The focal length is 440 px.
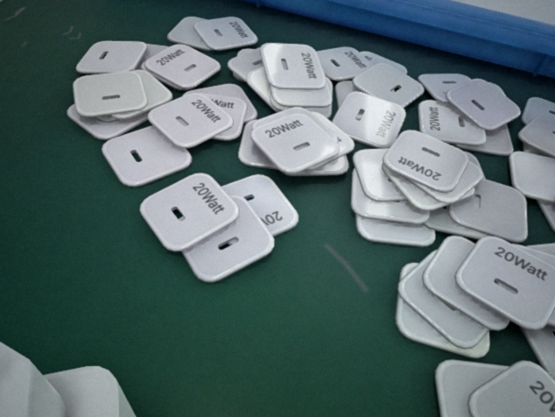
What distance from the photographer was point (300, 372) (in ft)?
0.451

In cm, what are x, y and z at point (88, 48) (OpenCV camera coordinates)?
(-10.3, -8.7, 24.2)

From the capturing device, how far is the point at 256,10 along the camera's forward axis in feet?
0.942

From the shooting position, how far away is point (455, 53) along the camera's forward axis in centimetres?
27.4

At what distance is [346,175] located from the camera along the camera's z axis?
19.6cm

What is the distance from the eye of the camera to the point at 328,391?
0.441 feet

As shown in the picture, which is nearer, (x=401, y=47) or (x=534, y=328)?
(x=534, y=328)

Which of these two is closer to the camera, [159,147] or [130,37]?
[159,147]

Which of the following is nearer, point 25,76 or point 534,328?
point 534,328

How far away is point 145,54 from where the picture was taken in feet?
0.785

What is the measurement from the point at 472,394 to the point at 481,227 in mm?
68

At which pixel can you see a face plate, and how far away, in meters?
(231, 91), 0.225 meters

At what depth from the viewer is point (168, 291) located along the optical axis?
151 millimetres

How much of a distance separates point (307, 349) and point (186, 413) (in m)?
0.041

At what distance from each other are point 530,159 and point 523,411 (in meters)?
0.122

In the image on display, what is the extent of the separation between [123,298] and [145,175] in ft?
0.181

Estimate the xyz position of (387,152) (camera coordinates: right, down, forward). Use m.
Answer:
(0.047, -0.024, 0.189)

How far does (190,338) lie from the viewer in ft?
0.463
